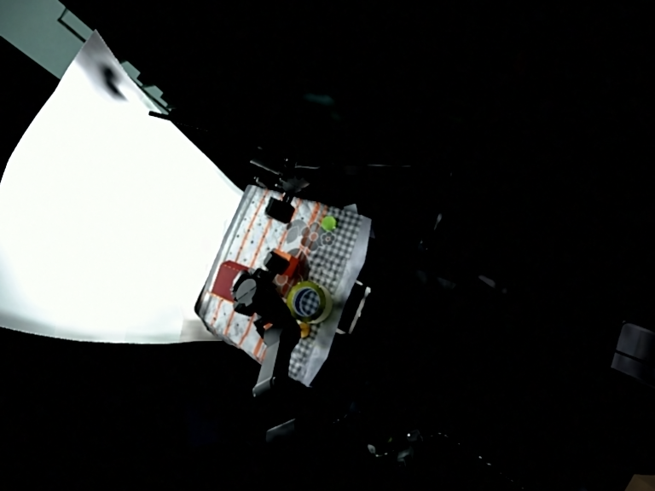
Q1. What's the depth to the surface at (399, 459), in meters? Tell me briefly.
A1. Estimated at 0.748 meters.

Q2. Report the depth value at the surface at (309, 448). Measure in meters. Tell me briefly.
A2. It's about 0.335 meters away.

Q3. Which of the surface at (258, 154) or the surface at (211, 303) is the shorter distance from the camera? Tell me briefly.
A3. The surface at (258, 154) is nearer the lens.

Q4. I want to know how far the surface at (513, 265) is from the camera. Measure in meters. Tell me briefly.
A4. About 1.179 meters from the camera.

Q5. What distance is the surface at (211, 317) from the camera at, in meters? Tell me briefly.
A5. Its depth is about 0.906 meters.

